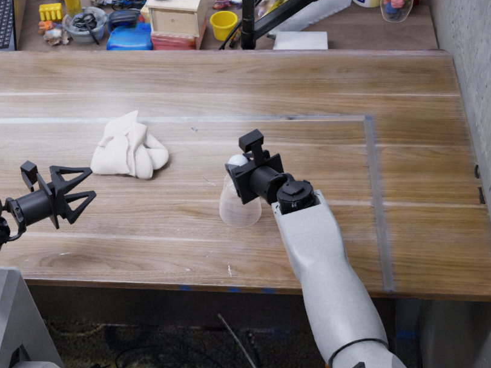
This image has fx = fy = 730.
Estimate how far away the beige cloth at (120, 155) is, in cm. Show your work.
Real size ≈ 15.6 cm
Edge pixels: (96, 173), (150, 134)
Size in the image = √((150 - 96)² + (173 - 134)²) = 67 px
Depth = focal length · real size / size in the image = 730 · 15.6 / 67 = 170.0 cm
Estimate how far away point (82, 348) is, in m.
2.372
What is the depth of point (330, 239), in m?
1.201
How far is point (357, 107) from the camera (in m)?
1.799
